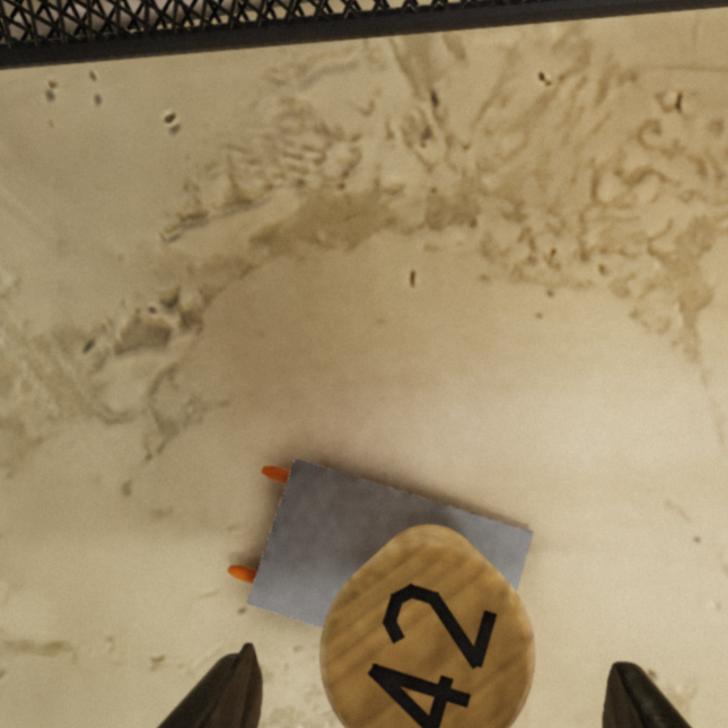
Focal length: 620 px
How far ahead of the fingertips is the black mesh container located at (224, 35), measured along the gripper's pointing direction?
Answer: 2.7 inches
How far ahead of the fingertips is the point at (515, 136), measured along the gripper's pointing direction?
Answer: 5.8 inches
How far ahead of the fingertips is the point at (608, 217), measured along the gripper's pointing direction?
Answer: 5.0 inches
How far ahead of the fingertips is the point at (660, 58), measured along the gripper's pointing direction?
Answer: 6.2 inches
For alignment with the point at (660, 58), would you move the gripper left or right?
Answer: Right
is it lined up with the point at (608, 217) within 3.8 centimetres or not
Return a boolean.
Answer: False
